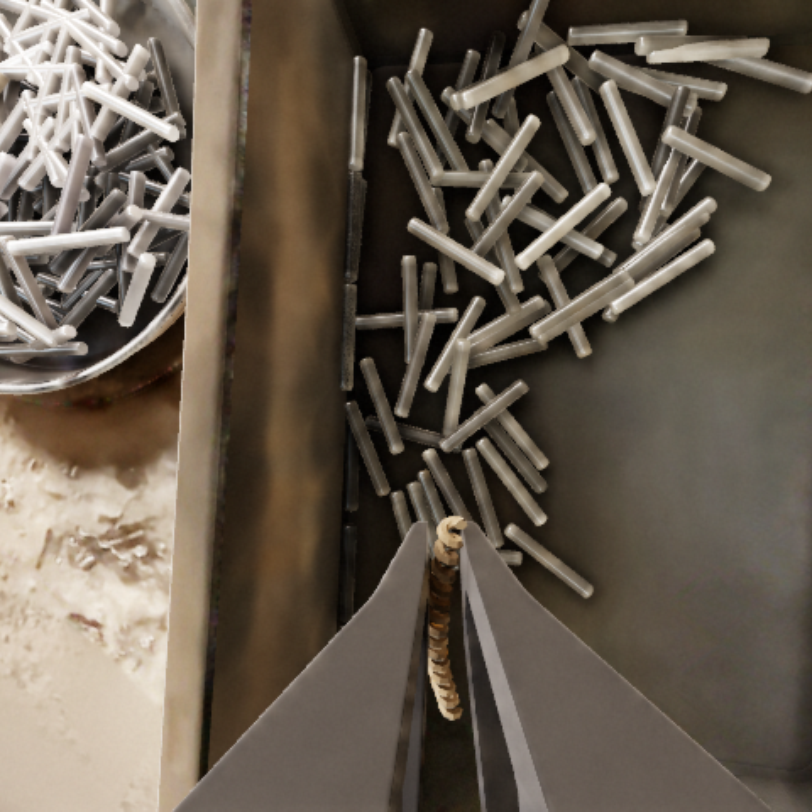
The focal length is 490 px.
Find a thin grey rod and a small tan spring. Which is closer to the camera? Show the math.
Thin grey rod: pixel (351, 440), depth ≈ 26.4 cm
Small tan spring: pixel (440, 619), depth ≈ 10.8 cm
Compare the depths: 10.8 < 26.4
Closer to the camera: small tan spring
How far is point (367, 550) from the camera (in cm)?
27.3
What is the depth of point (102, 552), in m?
0.303
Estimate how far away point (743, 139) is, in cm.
23.9
